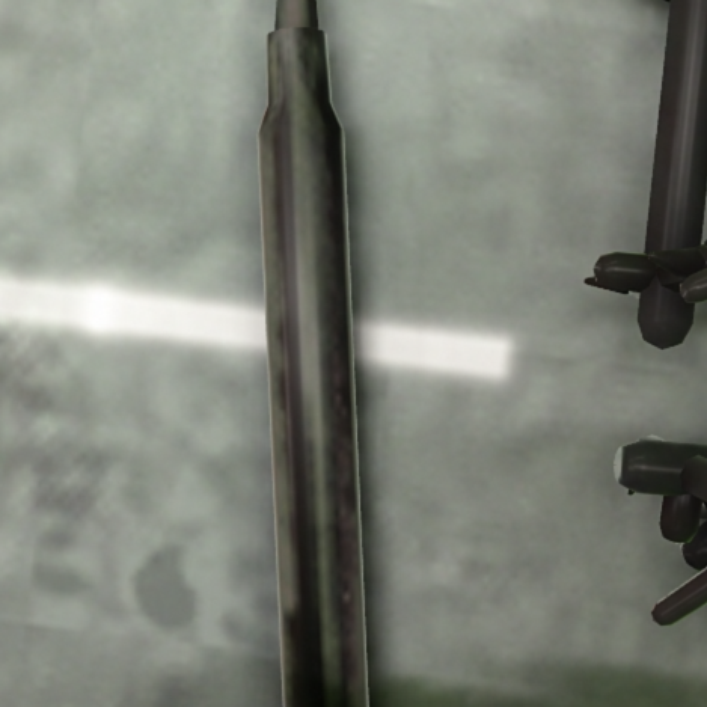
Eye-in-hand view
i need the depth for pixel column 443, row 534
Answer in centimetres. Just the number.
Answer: 13
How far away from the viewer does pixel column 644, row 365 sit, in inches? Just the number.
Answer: 5
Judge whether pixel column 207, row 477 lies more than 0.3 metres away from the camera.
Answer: no
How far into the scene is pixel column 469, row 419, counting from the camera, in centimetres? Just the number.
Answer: 13
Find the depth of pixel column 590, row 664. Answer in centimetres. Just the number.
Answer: 14
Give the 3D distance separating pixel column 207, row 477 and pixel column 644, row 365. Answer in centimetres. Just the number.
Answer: 7
